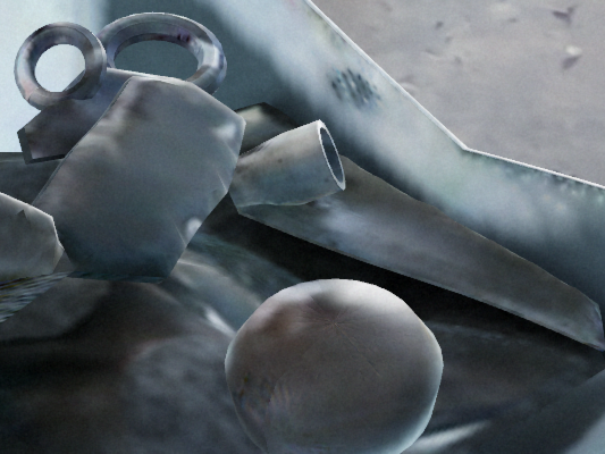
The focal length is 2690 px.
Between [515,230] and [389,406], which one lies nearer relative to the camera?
[389,406]

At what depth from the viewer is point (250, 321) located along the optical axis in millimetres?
454

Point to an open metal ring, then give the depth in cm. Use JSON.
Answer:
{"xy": [120, 32], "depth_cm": 56.9}

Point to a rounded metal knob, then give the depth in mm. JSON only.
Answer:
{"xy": [299, 401], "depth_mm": 443}

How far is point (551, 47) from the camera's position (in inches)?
29.43

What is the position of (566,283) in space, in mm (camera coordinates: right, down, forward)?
(53, 11, 541)

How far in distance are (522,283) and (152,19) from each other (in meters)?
0.104

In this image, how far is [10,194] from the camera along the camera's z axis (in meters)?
0.564

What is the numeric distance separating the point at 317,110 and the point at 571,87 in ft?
0.532

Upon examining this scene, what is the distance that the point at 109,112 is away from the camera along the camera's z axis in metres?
0.511

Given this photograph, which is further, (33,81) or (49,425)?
(33,81)

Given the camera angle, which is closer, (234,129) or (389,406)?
(389,406)

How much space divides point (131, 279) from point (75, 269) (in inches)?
0.51

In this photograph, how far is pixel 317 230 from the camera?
0.538 m

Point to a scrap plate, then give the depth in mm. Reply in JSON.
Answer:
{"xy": [387, 223], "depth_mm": 545}

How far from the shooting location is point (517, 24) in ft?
2.479

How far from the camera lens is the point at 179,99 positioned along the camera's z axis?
525 mm

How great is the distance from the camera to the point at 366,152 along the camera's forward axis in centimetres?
57.9

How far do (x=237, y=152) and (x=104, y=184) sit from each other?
0.048 m

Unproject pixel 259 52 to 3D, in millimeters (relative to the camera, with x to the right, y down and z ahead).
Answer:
(-10, -39, 598)
